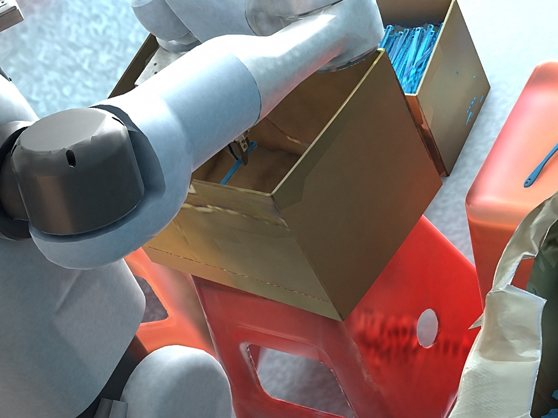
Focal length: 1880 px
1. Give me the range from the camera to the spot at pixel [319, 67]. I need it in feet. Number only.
6
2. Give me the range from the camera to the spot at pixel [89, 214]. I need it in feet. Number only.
5
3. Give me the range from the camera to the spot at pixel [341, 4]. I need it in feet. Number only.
6
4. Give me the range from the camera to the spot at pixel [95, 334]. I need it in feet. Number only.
6
